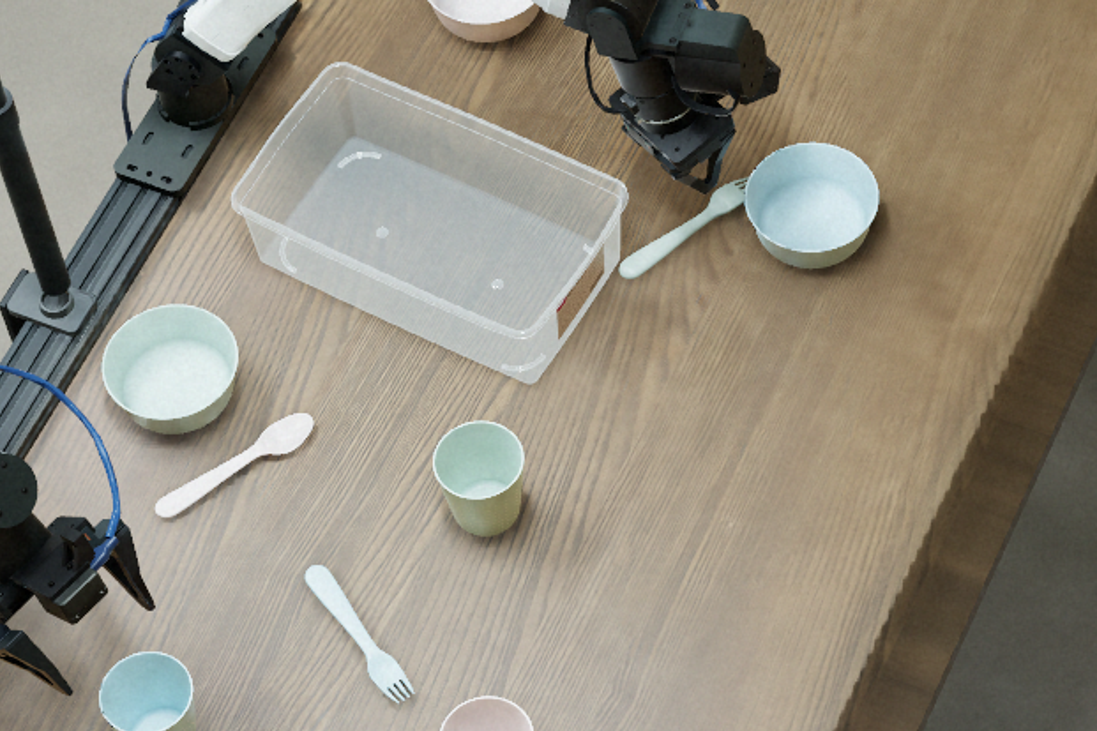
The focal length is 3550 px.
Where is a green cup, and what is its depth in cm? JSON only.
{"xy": [486, 452], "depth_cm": 300.8}
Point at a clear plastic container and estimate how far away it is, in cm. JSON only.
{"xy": [364, 180], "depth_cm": 321.8}
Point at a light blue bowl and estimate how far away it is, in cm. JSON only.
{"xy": [799, 196], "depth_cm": 318.3}
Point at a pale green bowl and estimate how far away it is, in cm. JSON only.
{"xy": [189, 373], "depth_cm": 311.4}
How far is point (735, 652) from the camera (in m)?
2.941
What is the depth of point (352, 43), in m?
3.308
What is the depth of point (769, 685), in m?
2.923
